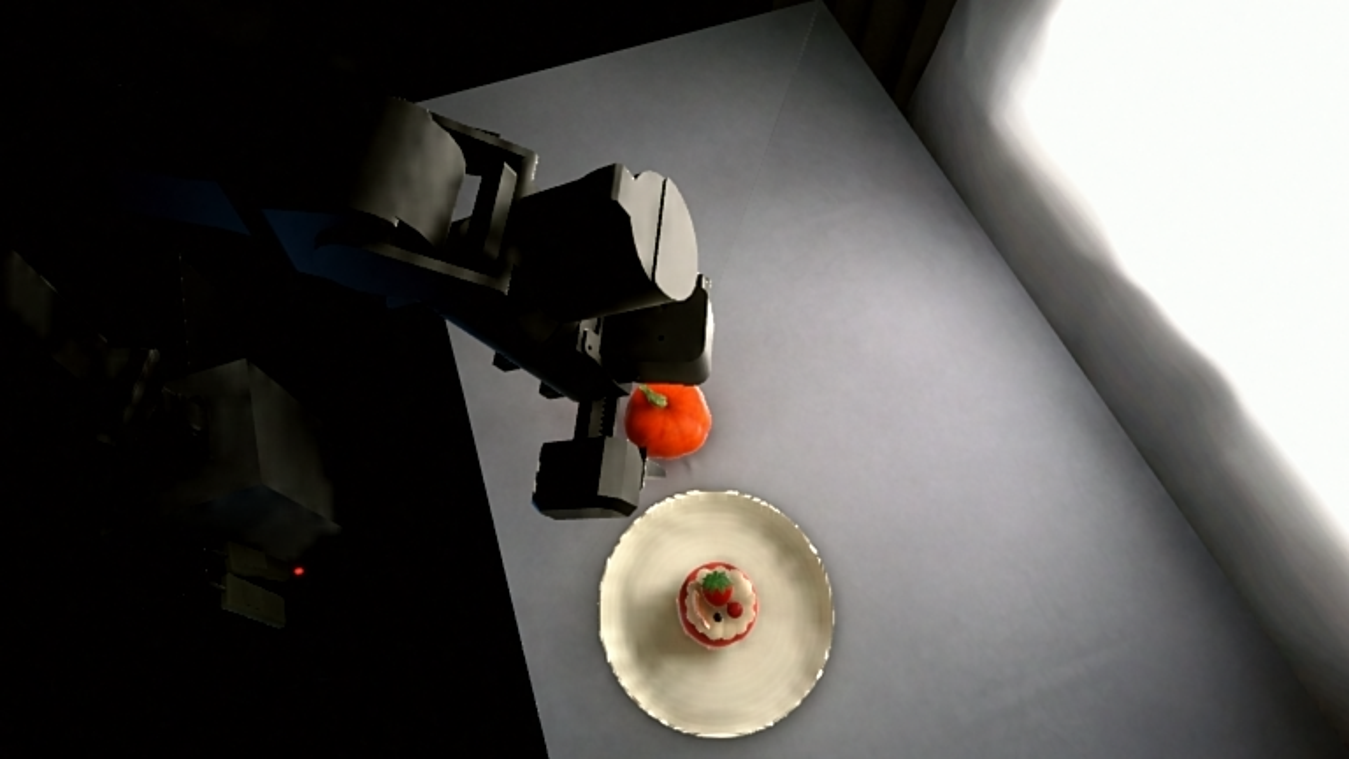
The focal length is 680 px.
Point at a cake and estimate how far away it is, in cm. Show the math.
Location: (724, 610)
Endpoints: (711, 562), (723, 648)
Apparent size = √((723 - 711)² + (648 - 562)²) = 87 px
Actual size ≈ 6.7 cm
Depth = focal length · actual size / apparent size = 680 · 6.7 / 87 = 52.4 cm
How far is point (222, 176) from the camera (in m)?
0.26
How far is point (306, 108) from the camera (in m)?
0.27
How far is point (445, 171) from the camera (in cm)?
28.3
